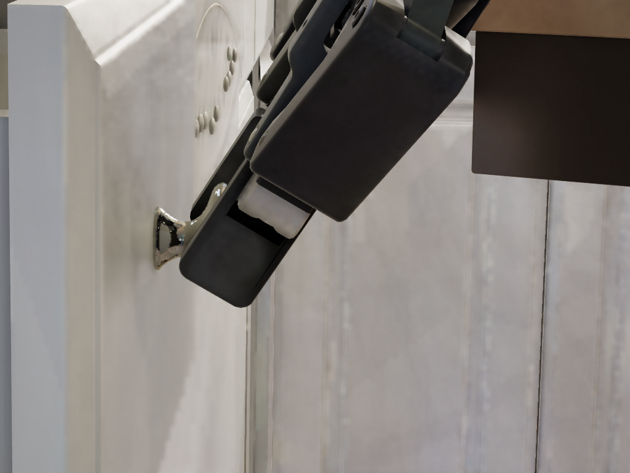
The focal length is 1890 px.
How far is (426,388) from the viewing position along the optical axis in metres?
2.157

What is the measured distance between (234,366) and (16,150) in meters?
0.885

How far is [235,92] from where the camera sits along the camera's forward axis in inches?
44.09

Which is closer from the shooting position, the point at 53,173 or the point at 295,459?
the point at 53,173

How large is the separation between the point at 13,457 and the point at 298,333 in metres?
1.765

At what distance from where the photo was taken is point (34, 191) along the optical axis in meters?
0.374

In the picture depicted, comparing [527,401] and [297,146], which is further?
[527,401]

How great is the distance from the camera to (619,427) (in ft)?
7.097

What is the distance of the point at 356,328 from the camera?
7.038 ft

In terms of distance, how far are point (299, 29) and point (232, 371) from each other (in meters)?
0.788

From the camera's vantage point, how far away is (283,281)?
213.6cm

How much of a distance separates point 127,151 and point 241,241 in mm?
60

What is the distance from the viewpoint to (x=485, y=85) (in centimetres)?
74.5

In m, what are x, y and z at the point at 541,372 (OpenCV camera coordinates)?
(0.260, 0.156, 2.167)

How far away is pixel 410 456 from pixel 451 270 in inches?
8.77

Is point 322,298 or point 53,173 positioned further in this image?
point 322,298

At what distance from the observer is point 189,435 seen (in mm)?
933

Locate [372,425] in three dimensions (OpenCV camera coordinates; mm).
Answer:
(66, 217, 2167)

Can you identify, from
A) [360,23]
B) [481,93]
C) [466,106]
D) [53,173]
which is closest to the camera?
[53,173]

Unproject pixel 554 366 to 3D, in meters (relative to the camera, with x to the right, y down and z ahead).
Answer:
(0.272, 0.148, 2.151)

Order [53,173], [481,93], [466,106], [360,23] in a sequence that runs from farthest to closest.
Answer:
[466,106]
[481,93]
[360,23]
[53,173]

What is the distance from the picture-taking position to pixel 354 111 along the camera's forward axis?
16.83 inches

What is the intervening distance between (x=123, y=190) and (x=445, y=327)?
1729mm
